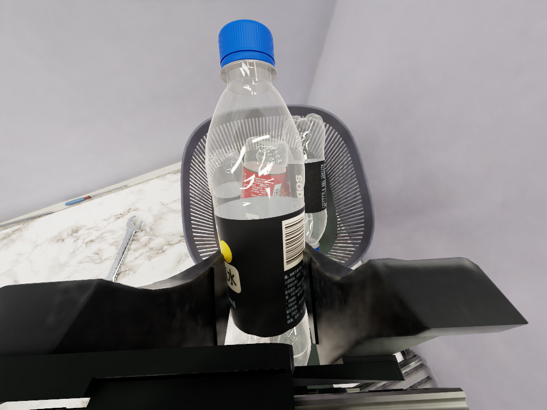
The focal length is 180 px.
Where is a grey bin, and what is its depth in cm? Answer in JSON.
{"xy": [302, 111], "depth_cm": 27.9}
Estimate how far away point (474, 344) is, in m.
0.31
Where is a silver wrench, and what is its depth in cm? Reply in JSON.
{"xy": [116, 265], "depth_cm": 48.2}
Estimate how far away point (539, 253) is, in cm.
19.3
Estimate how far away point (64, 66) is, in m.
0.27
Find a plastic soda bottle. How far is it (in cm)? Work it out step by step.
Position in the image: (262, 309)
Edge pixels: (213, 210), (304, 207)
Span in pixels = √((304 - 213)² + (210 - 207)²) = 91 px
True span ≈ 5.3 cm
Depth = focal length · true span / span in pixels = 180 · 5.3 / 91 = 10.5 cm
